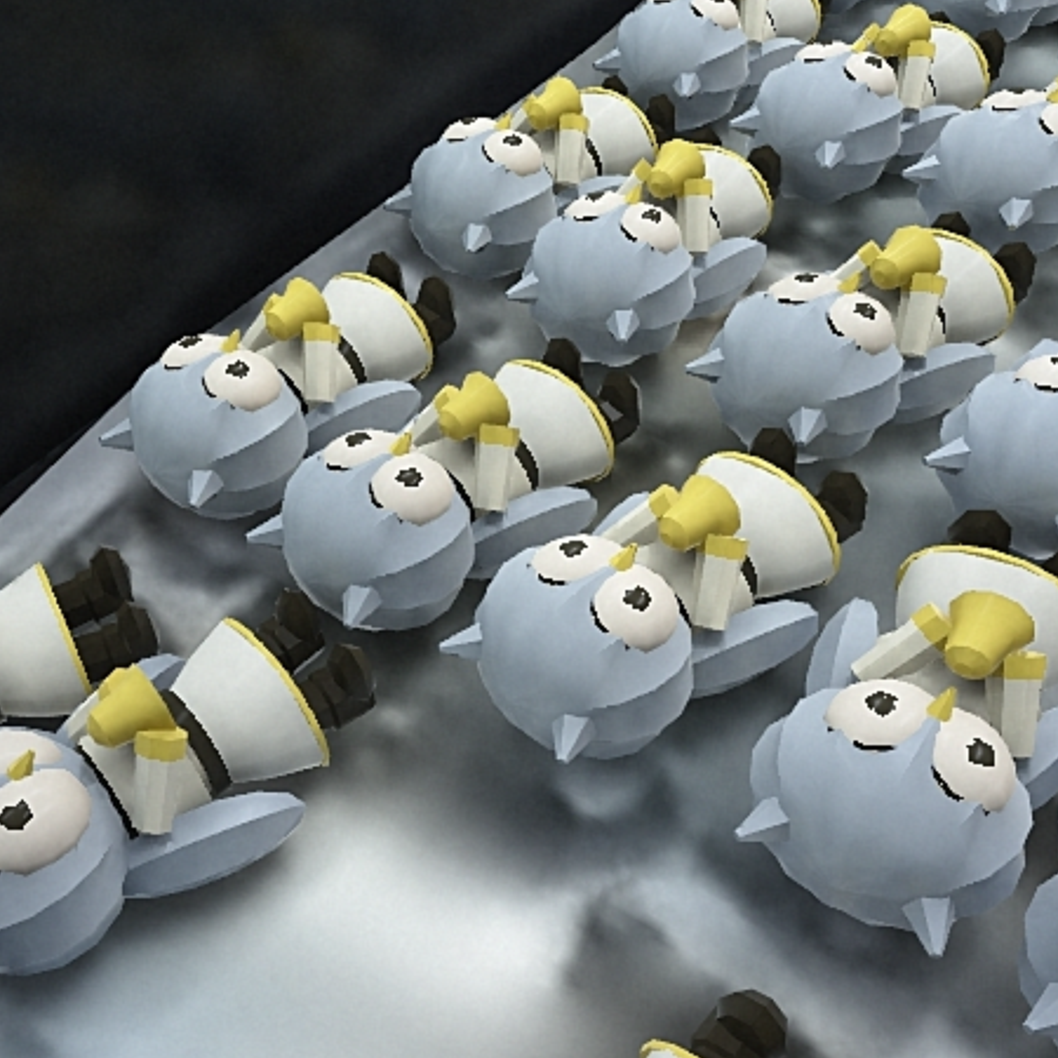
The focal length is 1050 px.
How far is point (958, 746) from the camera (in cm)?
10.8
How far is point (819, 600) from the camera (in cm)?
15.5
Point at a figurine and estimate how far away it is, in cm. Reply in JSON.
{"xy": [786, 360], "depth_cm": 15.1}
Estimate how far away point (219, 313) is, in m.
0.20
